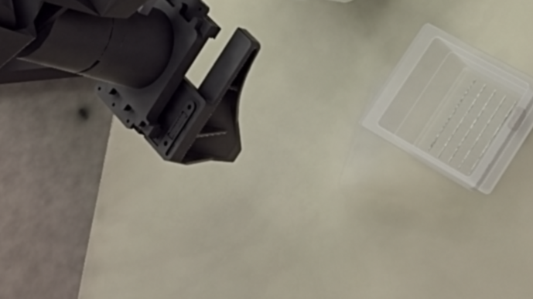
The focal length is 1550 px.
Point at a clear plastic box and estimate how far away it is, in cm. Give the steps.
Position in the image: (479, 138)
Edge pixels: (393, 70), (521, 145)
Size in the image = √((521 - 393)² + (145 - 70)²) = 148 px
True size ≈ 11.7 cm
Distance from the camera = focal length × true size / size in the image = 1550 × 11.7 / 148 = 122.5 cm
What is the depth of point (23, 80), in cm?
234.1
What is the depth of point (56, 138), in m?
2.334
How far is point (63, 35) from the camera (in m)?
0.965
